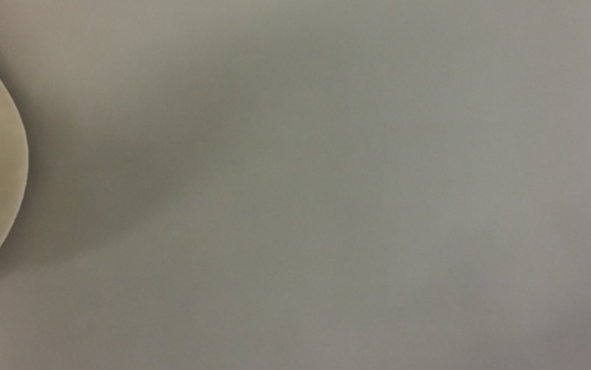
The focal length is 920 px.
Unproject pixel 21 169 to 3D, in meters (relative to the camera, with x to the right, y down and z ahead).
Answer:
(-0.051, -0.003, 0.171)

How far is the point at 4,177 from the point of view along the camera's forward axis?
163 millimetres

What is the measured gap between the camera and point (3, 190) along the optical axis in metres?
0.16

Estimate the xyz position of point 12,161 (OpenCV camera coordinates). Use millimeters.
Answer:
(-51, -4, 166)

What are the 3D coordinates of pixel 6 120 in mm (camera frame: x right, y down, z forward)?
(-54, -12, 170)

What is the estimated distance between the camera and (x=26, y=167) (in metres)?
0.18

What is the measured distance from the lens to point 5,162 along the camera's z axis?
16.3 centimetres

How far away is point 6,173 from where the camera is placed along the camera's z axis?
0.16 meters

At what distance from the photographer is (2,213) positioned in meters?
0.17

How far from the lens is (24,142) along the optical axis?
176 mm

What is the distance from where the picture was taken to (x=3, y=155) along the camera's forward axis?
0.534 feet

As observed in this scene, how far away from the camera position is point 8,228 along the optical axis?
0.17 m
